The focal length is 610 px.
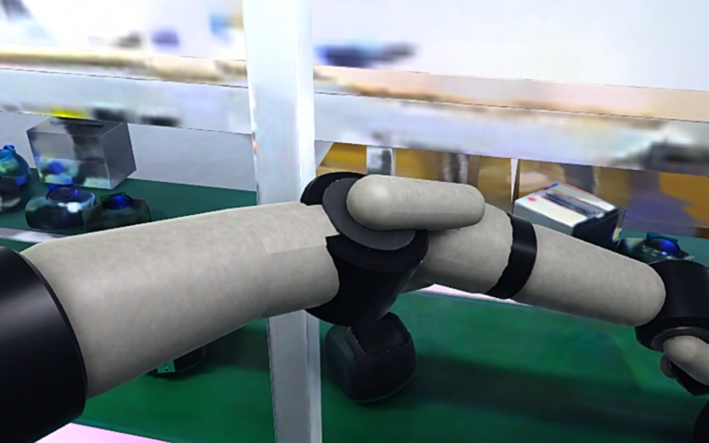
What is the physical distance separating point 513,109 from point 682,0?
0.792 ft

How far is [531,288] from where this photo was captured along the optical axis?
0.442 m

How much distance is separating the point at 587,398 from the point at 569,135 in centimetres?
36.9

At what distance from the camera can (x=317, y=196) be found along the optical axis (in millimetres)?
382

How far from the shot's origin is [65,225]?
4.002ft

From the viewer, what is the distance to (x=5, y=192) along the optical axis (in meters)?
1.280

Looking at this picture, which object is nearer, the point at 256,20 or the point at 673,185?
the point at 256,20

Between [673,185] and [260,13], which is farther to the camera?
[673,185]

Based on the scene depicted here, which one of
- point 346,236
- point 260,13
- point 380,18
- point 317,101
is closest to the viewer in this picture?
point 346,236

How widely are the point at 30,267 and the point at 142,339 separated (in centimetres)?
5.8

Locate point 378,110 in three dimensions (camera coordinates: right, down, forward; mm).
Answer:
(37, -166, 911)

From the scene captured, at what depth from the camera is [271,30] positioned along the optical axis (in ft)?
1.482

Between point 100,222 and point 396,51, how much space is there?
0.664 metres

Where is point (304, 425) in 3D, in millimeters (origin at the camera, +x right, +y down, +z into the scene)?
(-54, 216, 647)

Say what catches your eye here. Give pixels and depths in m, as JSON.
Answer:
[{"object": "black round housing", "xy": [373, 369], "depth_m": 0.783}]

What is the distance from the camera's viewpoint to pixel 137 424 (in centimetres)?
81.1

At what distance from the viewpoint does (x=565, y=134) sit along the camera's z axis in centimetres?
86.5

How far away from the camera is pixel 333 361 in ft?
2.768
